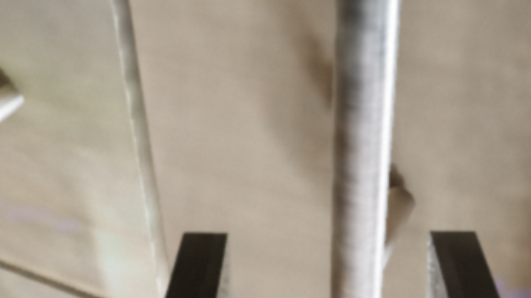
What lateral correction lines the TCP up with the spot at pixel [70, 173]? Tell me briefly.
3.3in to the left.
Aligning with the spot at pixel [68, 17]. Lateral correction? Vertical correction? Answer in a sentence.
Move the gripper 2.8in to the left and 0.8in up.
Forward gap along the tool axis between gripper tips and the spot at pixel [280, 187]? Tell me briefly.
Approximately 3.5in.
How far forward is the spot at pixel [68, 17], measured from the fingertips along where the gripper points? Tell me briefly.
4.1in ahead.
left or right of the gripper, the spot at pixel [280, 187]? Tell me briefly.
My answer: left.
